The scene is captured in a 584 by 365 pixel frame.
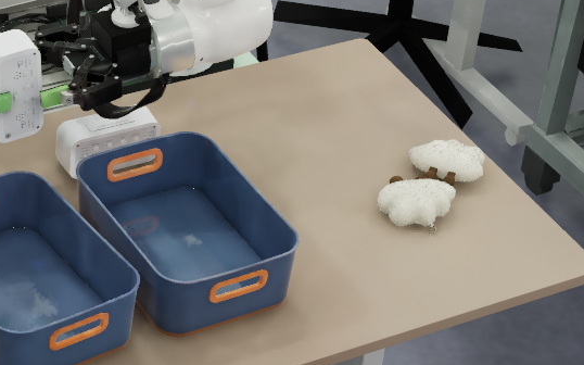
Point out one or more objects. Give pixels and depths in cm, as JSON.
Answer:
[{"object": "white plush toy", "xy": [423, 192], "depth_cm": 273.8}, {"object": "blue basket", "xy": [230, 266], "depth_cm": 261.5}]

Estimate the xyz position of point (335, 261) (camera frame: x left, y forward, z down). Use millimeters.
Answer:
(-57, 2666, 103)

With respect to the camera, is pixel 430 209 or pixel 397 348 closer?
pixel 430 209

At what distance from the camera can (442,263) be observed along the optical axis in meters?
2.69

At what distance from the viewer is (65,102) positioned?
254.0cm

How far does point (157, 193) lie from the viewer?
272.4 cm

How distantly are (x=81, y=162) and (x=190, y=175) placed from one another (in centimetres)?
17.6

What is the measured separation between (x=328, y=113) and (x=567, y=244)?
411 mm

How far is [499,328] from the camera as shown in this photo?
3.97 metres

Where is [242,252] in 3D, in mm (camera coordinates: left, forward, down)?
(64, 2642, 91)

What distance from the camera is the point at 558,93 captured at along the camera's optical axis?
4172mm

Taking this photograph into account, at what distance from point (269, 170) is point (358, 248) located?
0.20 m

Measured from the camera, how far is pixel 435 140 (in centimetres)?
284.6

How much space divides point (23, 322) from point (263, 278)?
300 mm

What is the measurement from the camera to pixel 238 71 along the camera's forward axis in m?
3.00

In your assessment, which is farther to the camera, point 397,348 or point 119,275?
point 397,348

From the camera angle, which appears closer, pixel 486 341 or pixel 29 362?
pixel 29 362

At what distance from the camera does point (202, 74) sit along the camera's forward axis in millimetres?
3218
